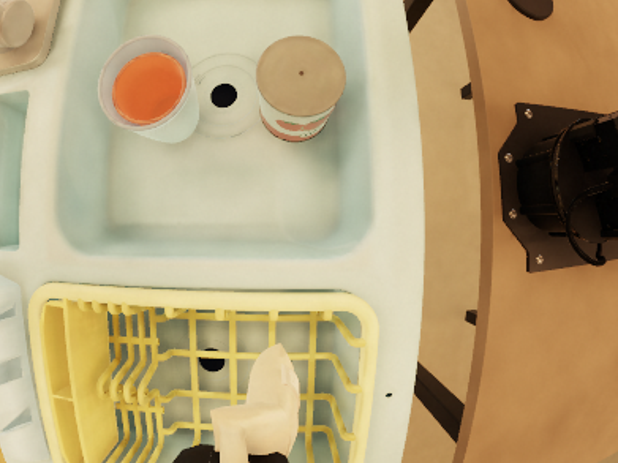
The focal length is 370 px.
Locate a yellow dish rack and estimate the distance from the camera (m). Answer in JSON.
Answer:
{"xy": [79, 342], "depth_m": 0.164}

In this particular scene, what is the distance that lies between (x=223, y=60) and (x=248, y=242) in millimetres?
125

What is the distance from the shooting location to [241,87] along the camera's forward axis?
227 millimetres

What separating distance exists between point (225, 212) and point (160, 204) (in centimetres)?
4.3

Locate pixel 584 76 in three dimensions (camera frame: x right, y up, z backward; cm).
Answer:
(31.8, 16.7, -30.9)

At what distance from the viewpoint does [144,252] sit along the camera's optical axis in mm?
178

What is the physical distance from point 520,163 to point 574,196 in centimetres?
6.8

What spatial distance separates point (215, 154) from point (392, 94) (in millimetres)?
116

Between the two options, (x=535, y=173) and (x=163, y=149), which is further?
(x=535, y=173)

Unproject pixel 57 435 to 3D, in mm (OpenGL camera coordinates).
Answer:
(-141, -122, -154)

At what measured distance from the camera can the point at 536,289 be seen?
0.995ft

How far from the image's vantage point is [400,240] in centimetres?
17.8

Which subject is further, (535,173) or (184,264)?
(535,173)

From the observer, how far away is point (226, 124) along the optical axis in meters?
0.227

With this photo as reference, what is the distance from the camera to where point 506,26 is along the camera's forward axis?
0.297 metres

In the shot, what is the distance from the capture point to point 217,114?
0.742 feet

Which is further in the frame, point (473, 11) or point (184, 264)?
point (473, 11)

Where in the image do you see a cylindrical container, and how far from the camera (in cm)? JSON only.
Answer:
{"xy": [312, 94], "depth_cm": 17.1}

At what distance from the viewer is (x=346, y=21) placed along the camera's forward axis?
19.8cm
